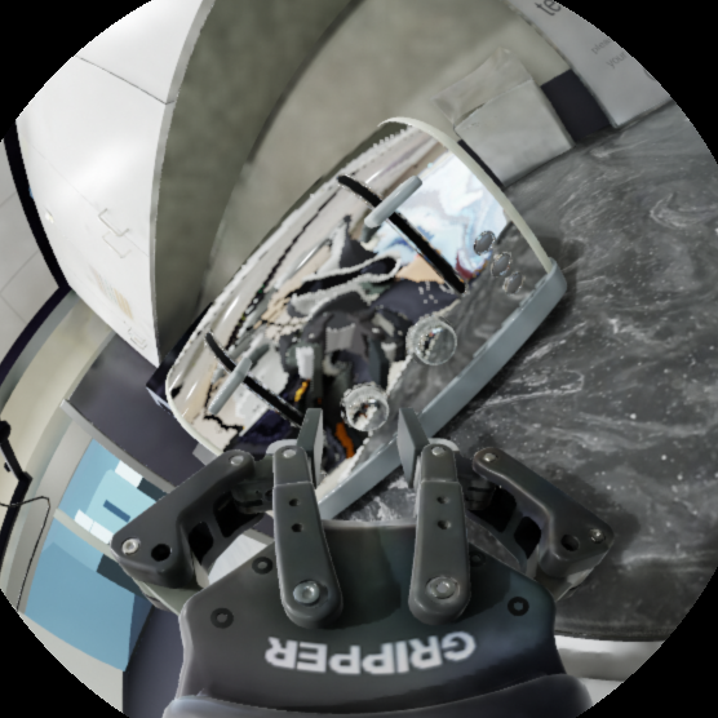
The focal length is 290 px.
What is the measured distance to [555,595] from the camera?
41 millimetres

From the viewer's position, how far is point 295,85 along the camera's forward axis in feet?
1.28

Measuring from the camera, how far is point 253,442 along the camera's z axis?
172 mm

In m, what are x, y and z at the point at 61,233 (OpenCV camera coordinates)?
(-1.184, -0.518, 0.619)

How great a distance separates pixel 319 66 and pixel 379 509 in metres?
0.70

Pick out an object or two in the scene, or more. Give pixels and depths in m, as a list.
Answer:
- cabinet door [111, 163]: 0.309 m
- paper bag [518, 124]: 0.291 m

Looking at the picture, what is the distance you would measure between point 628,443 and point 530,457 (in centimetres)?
5.4

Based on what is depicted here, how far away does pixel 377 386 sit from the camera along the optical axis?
166 mm

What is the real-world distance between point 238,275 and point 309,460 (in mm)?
121

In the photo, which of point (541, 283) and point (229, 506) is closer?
point (229, 506)

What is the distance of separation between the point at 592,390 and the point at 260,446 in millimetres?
201

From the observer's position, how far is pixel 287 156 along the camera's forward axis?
0.54 meters

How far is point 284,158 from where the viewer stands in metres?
0.55

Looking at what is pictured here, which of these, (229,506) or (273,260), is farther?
(273,260)

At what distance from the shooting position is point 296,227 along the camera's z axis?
145mm

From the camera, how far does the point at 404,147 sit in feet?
0.43

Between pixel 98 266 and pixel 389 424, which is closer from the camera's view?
pixel 389 424

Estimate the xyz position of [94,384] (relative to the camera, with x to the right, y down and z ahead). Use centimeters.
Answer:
(-162.5, 14.4, 123.5)
